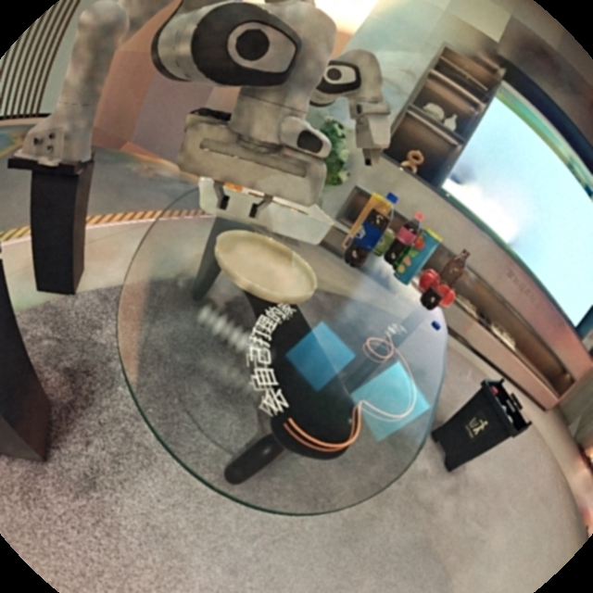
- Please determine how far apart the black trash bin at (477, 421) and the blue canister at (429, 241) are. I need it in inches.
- Roughly 26 inches.
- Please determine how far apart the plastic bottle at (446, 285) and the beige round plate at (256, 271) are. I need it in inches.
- Roughly 23 inches.
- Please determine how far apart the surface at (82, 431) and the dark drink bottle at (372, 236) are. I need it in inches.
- Roughly 32 inches.
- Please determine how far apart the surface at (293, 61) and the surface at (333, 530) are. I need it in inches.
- Roughly 33 inches.
